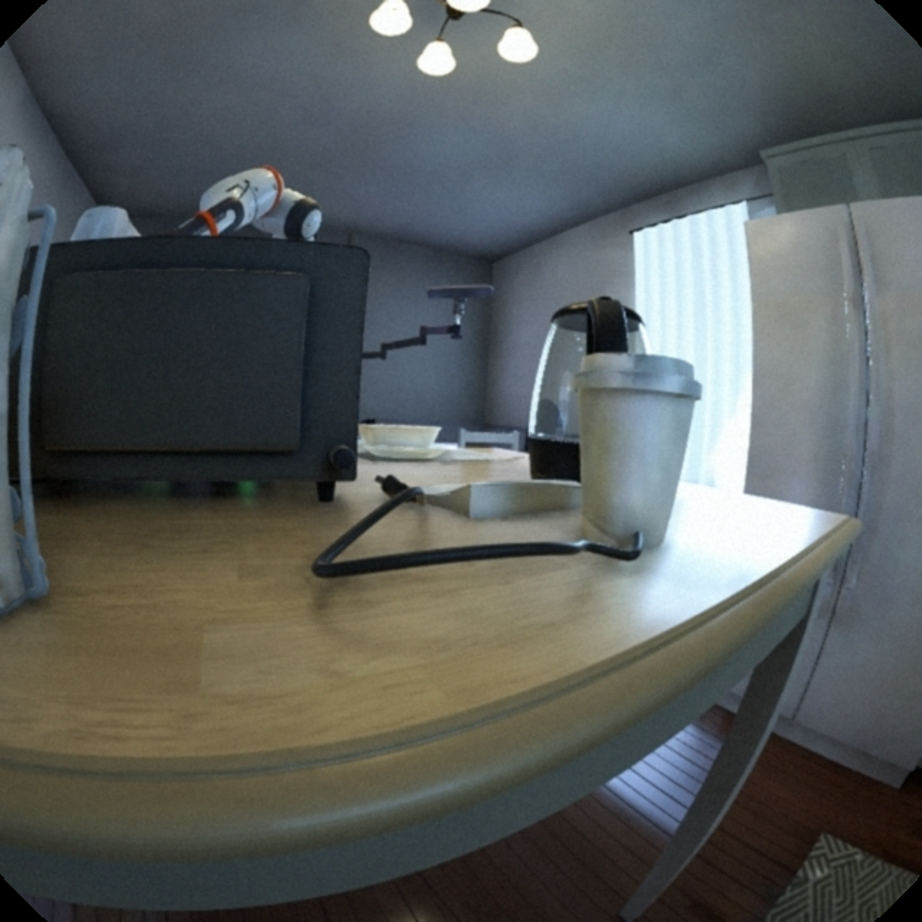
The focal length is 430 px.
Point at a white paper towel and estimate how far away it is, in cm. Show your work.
Position in the image: (481, 503)
Opposite edges: (499, 481), (501, 515)
Apparent size = √((501 − 499)² + (515 − 481)²) = 34 px
Physical size ≈ 2.7 cm
Distance = focal length × physical size ÷ apparent size = 430 × 2.7 ÷ 34 = 34.1 cm
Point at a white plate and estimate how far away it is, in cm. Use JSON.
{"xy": [402, 453], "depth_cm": 63.2}
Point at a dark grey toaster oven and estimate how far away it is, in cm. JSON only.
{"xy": [160, 313], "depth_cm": 23.2}
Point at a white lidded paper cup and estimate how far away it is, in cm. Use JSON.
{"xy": [649, 461], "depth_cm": 23.7}
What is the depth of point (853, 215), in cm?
74.2
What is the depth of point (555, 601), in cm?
17.4
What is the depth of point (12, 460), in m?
0.20
